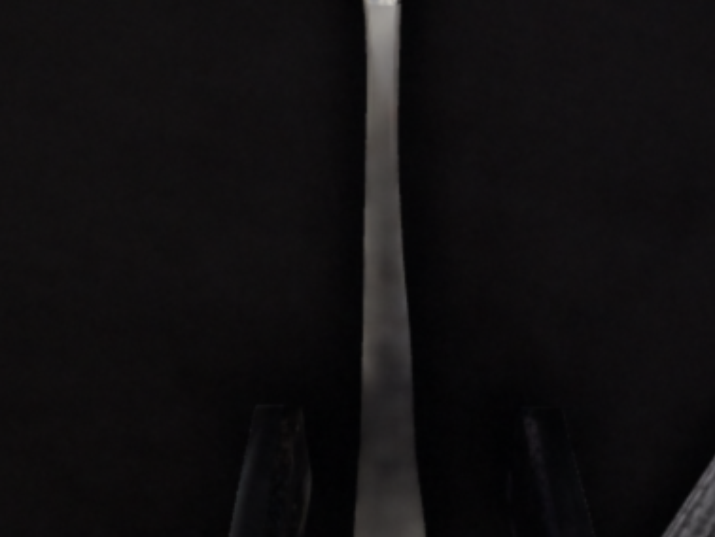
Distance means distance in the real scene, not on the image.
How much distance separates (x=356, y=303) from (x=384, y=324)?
0.043 ft

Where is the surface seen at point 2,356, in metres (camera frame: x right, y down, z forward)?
(-0.061, 0.015, 0.131)

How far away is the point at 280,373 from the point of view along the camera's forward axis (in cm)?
13.0

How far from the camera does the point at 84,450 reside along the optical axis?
13.3 cm

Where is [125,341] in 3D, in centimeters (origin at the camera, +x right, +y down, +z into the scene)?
(-3.9, 1.3, 13.0)

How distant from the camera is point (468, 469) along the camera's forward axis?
0.429 feet

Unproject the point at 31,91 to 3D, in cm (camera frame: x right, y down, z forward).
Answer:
(-5.2, -2.8, 12.5)

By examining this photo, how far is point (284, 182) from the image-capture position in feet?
0.411

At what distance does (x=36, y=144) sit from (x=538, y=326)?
8.8 cm

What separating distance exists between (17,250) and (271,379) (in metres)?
0.047

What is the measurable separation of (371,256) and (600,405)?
50mm

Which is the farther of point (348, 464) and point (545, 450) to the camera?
point (348, 464)

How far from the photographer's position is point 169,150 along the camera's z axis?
0.411ft

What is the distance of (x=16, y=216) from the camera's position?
0.128 metres

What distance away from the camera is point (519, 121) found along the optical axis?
12.3 centimetres

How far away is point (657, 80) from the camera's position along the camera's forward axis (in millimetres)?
121

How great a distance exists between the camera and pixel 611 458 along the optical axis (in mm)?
130

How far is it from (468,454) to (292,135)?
0.204 ft
